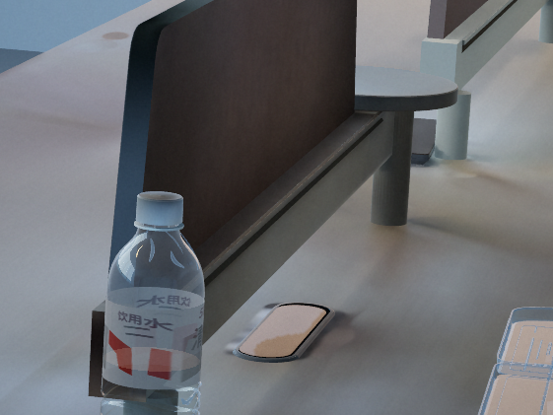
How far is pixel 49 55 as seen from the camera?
394.6 cm

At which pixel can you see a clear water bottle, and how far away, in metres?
(150, 389), 1.947 metres

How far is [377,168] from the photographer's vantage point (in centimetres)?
289.4

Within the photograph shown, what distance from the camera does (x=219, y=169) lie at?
2277mm

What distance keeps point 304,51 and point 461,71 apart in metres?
0.85

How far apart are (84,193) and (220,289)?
857 mm

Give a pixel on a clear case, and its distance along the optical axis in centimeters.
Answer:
[539,392], 237.5 centimeters

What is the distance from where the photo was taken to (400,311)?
2637mm

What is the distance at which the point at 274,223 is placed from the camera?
2.41 meters

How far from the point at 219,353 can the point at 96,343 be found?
1.445ft

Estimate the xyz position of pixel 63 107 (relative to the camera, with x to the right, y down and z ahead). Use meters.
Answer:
(-0.252, -0.118, 3.559)

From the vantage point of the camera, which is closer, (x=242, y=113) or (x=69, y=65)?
(x=242, y=113)

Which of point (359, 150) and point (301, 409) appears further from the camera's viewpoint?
point (359, 150)

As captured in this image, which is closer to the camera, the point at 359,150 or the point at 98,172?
the point at 359,150

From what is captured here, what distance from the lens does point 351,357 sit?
97.07 inches

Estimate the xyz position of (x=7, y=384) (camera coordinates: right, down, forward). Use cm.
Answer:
(-20.7, 13.7, 232.0)

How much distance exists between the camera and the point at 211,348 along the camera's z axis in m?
2.47

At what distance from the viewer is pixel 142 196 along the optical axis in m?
1.95

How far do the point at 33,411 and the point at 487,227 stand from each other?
87.1 cm
